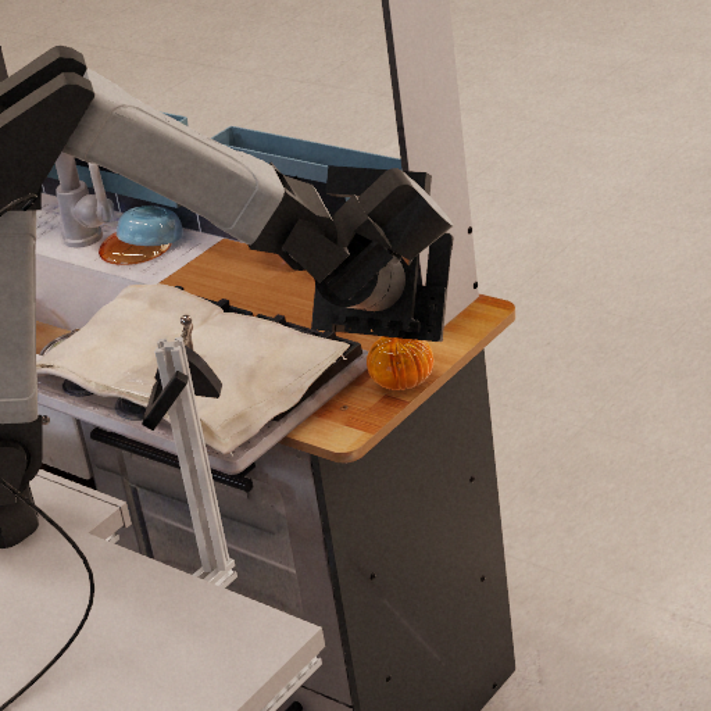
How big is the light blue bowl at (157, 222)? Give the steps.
True span ≈ 7.4 cm
Opposite edges: (118, 225), (181, 225)
Span in pixels = 181 - 118 = 63 px
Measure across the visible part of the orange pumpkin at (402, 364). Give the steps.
True span ≈ 6.5 cm
Opposite edges: (366, 361), (433, 367)
Span in pixels = √((433 - 366)² + (367 - 361)²) = 67 px
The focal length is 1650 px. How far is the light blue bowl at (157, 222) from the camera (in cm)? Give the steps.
Distance from the camera = focal length · true span / span in pixels = 1650 · 7.4 / 63 = 193.8 cm
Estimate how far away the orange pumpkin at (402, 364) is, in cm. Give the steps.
Distance from the camera = focal length · true span / span in pixels = 1650 · 6.5 / 67 = 160.1 cm
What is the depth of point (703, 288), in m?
2.742
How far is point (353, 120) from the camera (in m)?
3.512
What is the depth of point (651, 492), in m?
2.292
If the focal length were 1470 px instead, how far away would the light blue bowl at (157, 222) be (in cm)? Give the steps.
Distance from the camera = focal length · true span / span in pixels = 1470 · 7.4 / 63 = 172.7 cm
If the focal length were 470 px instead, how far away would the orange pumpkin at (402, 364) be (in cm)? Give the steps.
Distance from the camera = focal length · true span / span in pixels = 470 · 6.5 / 67 = 45.6 cm
